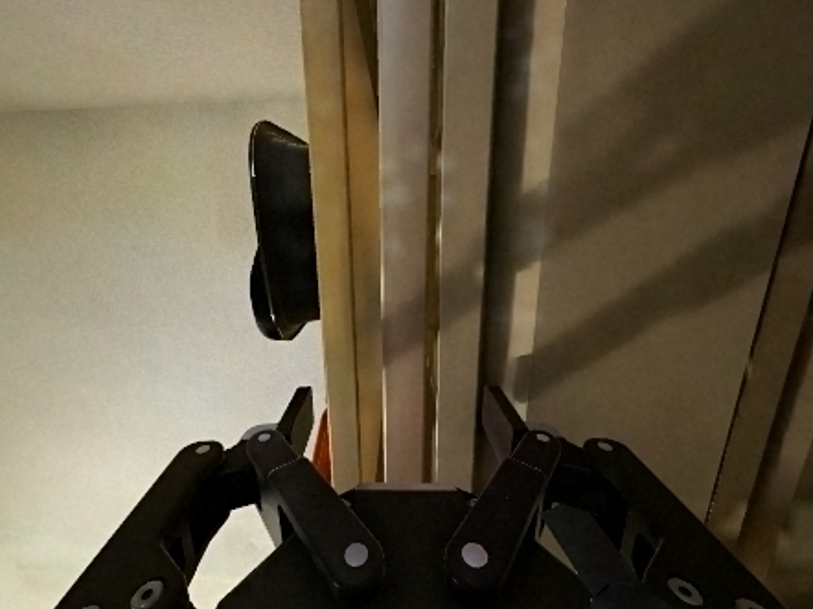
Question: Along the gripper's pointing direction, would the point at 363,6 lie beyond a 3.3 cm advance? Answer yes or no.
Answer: Yes.

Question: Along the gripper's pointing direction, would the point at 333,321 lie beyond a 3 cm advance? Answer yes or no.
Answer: No.

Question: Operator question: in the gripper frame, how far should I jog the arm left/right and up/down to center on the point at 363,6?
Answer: Left 1.9 cm; up 21.2 cm.

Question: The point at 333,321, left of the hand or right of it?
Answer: Left.

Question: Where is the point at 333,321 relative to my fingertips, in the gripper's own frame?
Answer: Left 3.5 cm; up 3.6 cm; forward 1.4 cm.

